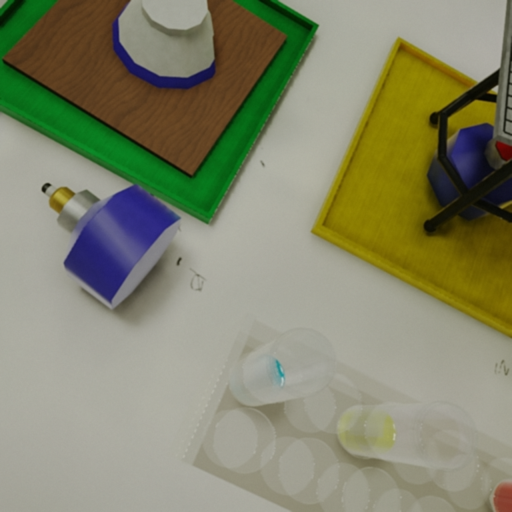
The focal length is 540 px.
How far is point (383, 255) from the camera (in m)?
0.396
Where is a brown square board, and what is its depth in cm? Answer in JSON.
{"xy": [93, 87], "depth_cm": 37.3}
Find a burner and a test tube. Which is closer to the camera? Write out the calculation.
Burner: pixel (95, 245), depth ≈ 28.9 cm
Test tube: pixel (402, 431), depth ≈ 25.2 cm
Compare the depths: 25.2 < 28.9
Closer to the camera: test tube
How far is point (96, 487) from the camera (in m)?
0.309
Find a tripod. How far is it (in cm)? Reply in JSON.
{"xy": [435, 119], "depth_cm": 43.5}
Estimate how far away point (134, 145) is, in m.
0.373
